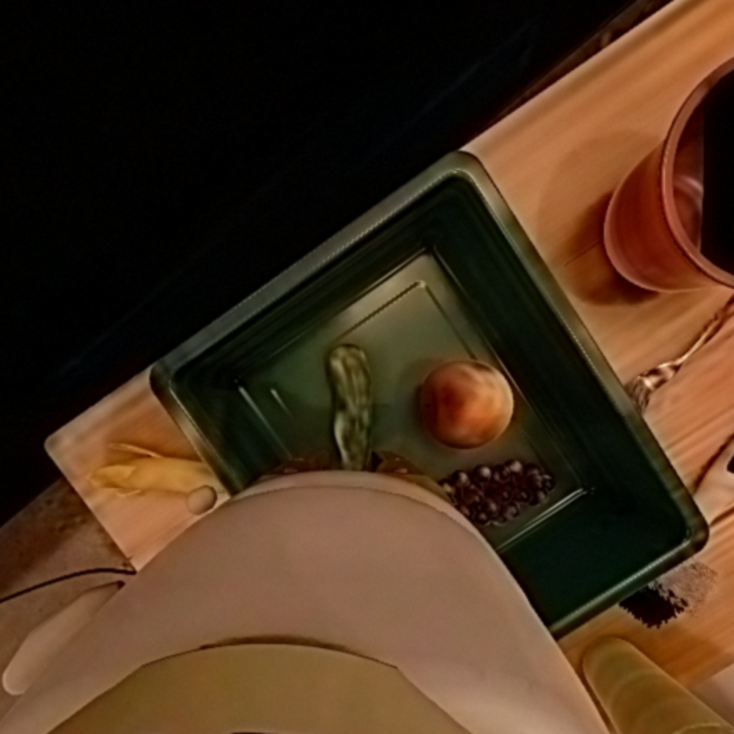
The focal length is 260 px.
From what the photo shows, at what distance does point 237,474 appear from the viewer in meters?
0.18

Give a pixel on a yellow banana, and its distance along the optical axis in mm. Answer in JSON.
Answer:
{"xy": [170, 480], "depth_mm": 224}

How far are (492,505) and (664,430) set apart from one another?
0.649 ft

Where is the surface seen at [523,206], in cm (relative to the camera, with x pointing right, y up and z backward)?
(14.6, 15.0, -27.0)

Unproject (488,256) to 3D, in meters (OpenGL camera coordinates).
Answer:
(0.091, 0.082, -0.212)

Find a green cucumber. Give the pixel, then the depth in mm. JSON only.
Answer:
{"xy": [346, 418], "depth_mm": 222}

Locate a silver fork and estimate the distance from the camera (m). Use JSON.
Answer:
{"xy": [647, 382], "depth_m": 0.266}

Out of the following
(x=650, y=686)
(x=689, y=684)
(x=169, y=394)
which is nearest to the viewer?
(x=169, y=394)

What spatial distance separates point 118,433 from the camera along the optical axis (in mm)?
252

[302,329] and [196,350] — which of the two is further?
[302,329]

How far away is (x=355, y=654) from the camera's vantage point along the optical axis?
0.03 m

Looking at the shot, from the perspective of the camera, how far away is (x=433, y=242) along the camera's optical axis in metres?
0.26

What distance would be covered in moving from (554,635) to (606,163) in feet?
1.34

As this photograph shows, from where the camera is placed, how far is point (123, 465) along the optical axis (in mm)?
234

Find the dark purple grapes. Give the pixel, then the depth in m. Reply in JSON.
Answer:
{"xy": [530, 485], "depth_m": 0.233}

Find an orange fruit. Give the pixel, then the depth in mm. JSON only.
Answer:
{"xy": [451, 413], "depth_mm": 189}

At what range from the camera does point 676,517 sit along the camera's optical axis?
0.19 meters

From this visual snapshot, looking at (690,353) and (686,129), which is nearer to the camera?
(686,129)

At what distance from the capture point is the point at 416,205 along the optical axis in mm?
194

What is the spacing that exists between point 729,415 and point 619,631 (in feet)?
0.81

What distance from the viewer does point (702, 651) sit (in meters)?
0.26

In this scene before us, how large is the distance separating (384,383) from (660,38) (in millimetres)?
405
